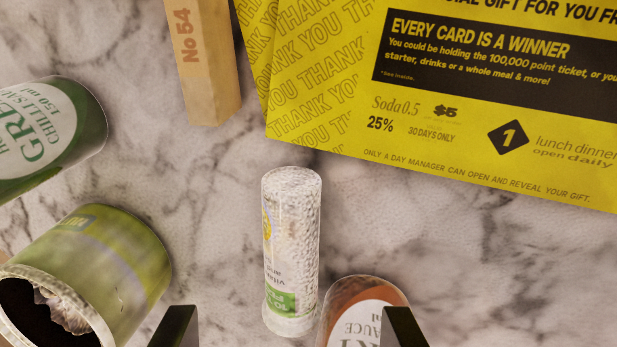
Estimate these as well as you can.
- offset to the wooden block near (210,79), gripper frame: 31 mm to the left, 68 mm up, 57 mm forward
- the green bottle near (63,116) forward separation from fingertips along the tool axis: 85 mm
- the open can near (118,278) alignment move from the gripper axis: 96 mm to the left, 41 mm down
